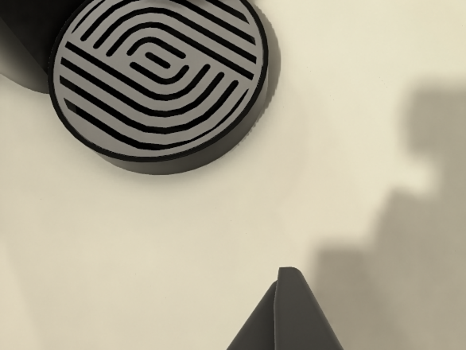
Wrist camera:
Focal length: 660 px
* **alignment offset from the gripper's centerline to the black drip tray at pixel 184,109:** Left by 5.9 centimetres, down by 6.6 centimetres.
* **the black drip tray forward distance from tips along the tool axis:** 22.6 centimetres.
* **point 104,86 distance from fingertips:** 26.7 centimetres.
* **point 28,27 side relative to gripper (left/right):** Left.
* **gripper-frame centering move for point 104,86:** Left by 10.2 centimetres, down by 5.8 centimetres.
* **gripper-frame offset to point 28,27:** Left by 12.6 centimetres, down by 2.1 centimetres, forward by 21.8 centimetres.
